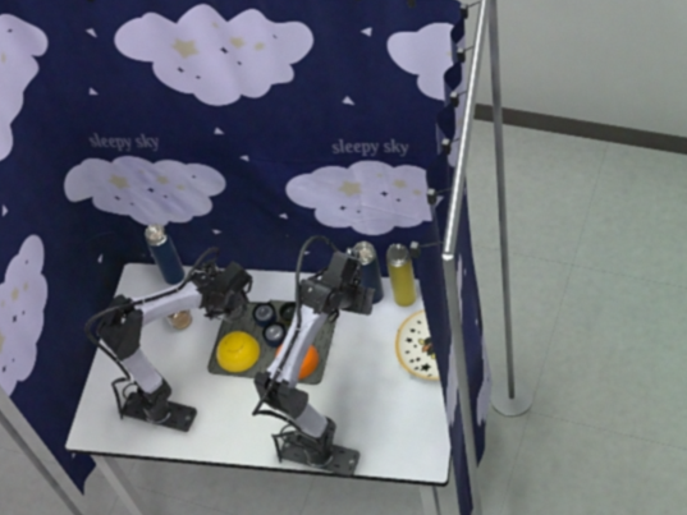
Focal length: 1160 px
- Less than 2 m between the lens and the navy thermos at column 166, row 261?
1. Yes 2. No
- 2
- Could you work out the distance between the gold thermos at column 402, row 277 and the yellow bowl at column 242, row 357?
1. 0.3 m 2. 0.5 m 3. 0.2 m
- 2
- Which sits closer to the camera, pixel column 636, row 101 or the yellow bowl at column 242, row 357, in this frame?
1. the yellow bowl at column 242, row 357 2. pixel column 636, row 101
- 1
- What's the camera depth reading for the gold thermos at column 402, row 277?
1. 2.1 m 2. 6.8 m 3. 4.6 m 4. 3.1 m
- 4
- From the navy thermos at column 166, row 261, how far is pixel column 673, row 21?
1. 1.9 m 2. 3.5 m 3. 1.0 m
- 1
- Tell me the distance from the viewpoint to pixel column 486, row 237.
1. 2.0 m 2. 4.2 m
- 2
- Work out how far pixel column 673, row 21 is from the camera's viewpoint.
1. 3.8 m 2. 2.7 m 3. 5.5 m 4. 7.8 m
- 1
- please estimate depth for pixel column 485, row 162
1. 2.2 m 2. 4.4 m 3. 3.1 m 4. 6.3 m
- 2
